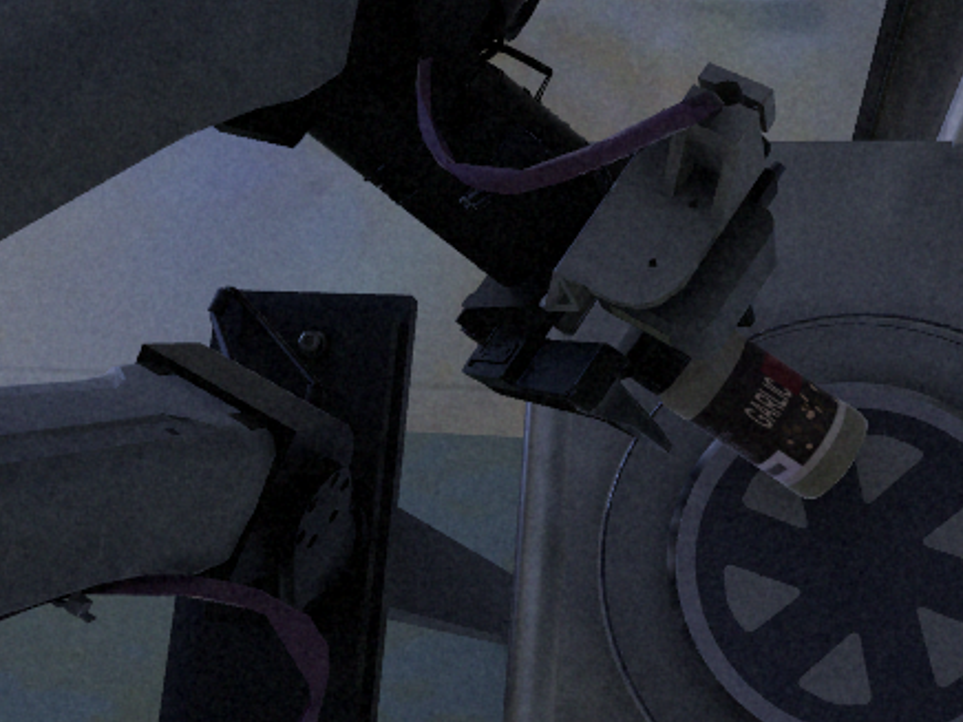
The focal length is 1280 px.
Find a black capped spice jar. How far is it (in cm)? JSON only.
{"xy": [820, 436], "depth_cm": 49.2}
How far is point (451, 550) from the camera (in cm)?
82.2
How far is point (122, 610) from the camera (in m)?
1.442
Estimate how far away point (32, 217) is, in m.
0.268
